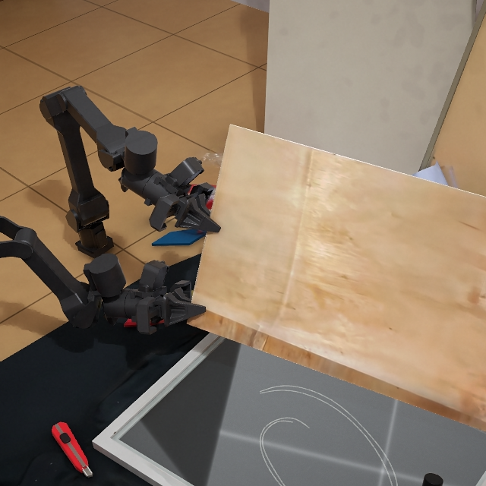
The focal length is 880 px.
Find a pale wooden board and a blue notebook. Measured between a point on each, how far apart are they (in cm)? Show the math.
Pale wooden board: pixel (348, 254), depth ~ 151.3 cm
Blue notebook: pixel (165, 241), depth ~ 204.8 cm
Offset in the image plane ~ 36.2 cm
Depth offset = 204.8 - 151.3 = 53.5 cm
Straight-line distance = sqrt(offset in the image plane**2 + depth offset**2) = sqrt(36.2**2 + 53.5**2) = 64.6 cm
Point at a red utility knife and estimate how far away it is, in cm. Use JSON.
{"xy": [70, 449], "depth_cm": 156.9}
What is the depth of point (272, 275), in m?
1.57
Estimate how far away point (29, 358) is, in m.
1.79
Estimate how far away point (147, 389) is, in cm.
169.0
